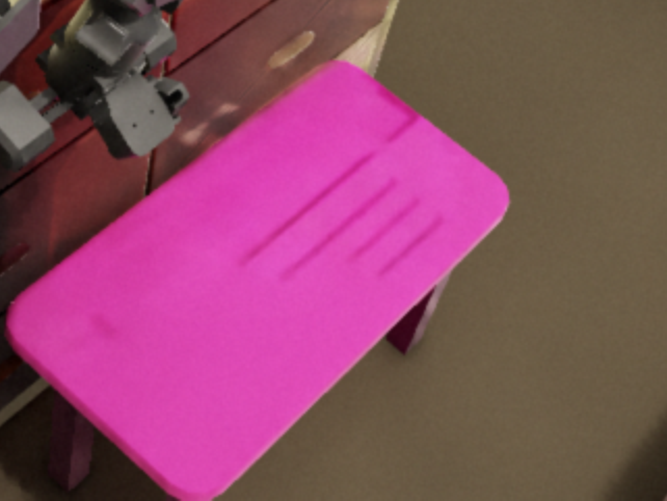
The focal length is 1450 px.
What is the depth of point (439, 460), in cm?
192.4
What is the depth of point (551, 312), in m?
2.110
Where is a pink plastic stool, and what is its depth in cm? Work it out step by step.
Position in the image: (177, 279)
Endpoints: (50, 448), (452, 139)
Span in pixels = √((452 − 50)² + (448 − 139)²) = 507 px
Real span ≈ 60.5 cm
Distance from the camera = focal length × real span ÷ span in pixels = 1450 × 60.5 ÷ 507 = 173.0 cm
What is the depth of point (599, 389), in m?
2.047
